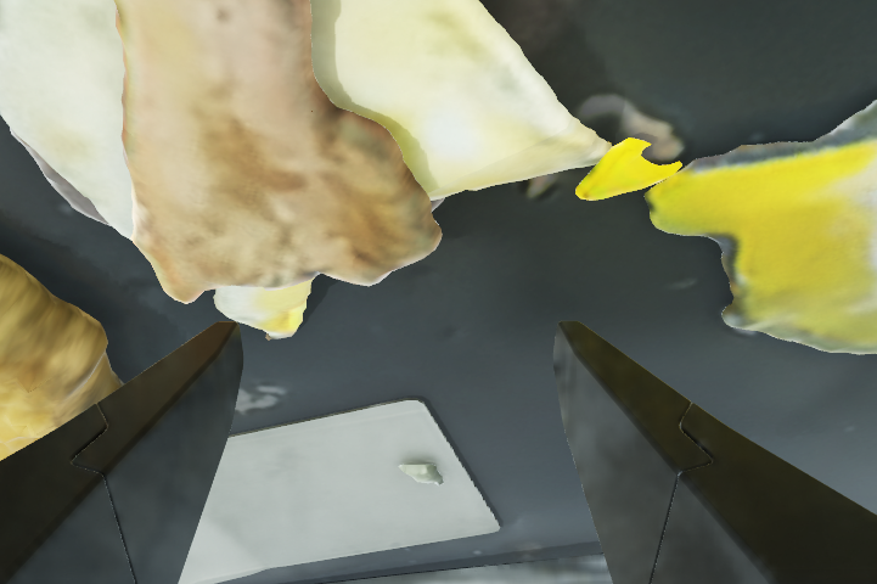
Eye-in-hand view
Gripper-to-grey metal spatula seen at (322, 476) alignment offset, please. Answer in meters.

0.03 m left, 0.14 m down

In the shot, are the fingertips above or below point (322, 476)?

above

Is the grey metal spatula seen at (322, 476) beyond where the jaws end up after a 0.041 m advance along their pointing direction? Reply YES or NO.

YES

